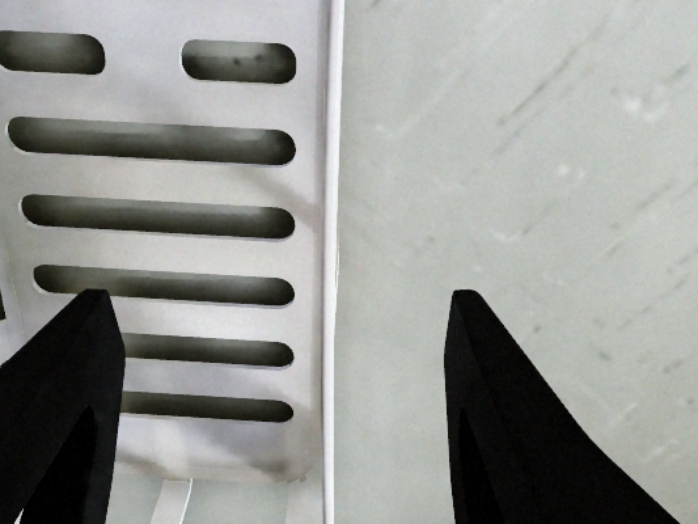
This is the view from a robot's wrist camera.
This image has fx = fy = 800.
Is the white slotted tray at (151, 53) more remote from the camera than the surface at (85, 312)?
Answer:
Yes
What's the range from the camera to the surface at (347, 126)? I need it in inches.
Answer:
About 7.3 inches
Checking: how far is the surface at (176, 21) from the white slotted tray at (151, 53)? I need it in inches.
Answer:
About 0.4 inches
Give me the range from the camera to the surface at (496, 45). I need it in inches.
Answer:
About 6.9 inches
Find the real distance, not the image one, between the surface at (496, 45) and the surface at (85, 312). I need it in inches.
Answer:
About 4.5 inches
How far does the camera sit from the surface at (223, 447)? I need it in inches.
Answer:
About 9.0 inches
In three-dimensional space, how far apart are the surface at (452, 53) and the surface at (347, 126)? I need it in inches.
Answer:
About 1.1 inches
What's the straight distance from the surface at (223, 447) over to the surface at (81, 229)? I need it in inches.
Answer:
About 2.9 inches
